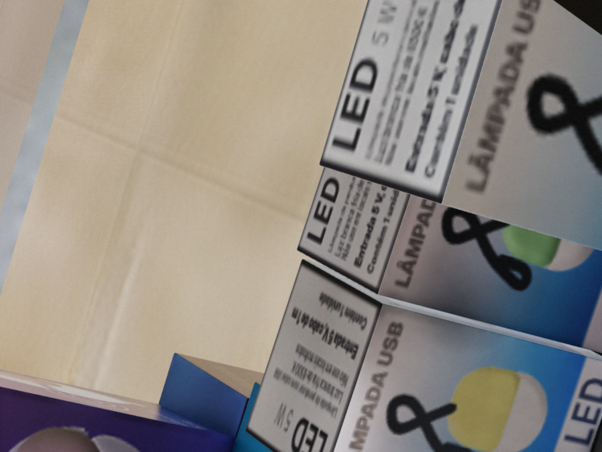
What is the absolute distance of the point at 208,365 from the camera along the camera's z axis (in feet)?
2.931

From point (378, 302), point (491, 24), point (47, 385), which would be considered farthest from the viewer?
point (47, 385)

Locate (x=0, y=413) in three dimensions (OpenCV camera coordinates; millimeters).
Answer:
(-110, 68, 792)

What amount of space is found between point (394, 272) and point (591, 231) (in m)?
0.180

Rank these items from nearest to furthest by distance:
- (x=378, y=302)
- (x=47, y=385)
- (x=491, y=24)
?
(x=491, y=24)
(x=378, y=302)
(x=47, y=385)

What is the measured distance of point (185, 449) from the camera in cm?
83.0

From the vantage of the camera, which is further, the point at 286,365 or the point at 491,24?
the point at 286,365

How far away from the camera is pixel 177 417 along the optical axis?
861mm

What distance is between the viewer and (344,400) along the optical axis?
670mm

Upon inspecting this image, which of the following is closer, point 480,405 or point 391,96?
point 391,96

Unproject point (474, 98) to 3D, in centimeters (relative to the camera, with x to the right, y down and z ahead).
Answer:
(3.8, -2.8, 47.2)

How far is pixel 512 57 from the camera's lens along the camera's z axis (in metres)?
0.474

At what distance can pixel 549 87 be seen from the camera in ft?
1.575

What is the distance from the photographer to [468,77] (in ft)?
1.557

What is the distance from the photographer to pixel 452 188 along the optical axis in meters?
0.473

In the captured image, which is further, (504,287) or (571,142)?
(504,287)

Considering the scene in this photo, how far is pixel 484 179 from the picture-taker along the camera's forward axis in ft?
1.563

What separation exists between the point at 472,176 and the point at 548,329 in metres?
0.232

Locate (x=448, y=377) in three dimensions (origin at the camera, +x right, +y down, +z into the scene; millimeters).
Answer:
(46, 47, 681)

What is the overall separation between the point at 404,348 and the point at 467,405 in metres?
0.032

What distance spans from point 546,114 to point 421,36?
0.117 feet

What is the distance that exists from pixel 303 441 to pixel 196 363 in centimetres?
20.9

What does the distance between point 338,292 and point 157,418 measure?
0.166 metres
